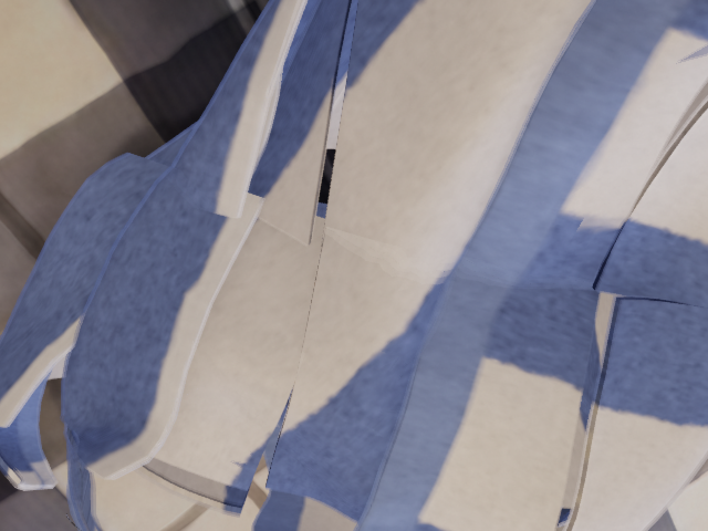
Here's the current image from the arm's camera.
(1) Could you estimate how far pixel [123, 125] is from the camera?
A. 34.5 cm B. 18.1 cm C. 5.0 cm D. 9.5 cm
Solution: A. 34.5 cm
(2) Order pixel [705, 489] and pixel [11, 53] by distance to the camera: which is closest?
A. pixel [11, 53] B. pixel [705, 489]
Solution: A. pixel [11, 53]
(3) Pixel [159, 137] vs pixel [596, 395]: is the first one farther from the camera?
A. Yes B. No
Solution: A. Yes
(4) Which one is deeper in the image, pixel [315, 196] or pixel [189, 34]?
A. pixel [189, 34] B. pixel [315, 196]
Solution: A. pixel [189, 34]
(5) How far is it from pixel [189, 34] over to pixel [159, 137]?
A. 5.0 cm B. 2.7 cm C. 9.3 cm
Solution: A. 5.0 cm
